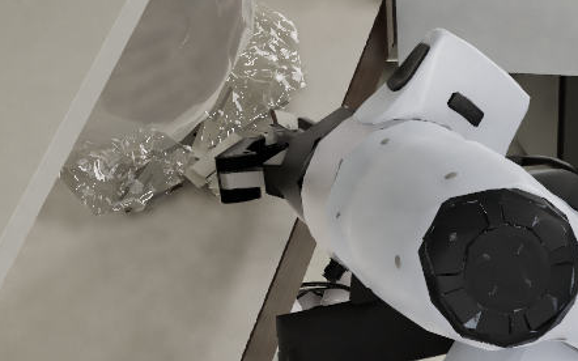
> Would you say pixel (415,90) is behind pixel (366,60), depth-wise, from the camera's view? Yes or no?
No.
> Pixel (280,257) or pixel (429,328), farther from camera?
Pixel (280,257).
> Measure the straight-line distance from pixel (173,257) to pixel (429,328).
0.333 m.
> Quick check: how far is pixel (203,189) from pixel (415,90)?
0.276 m.
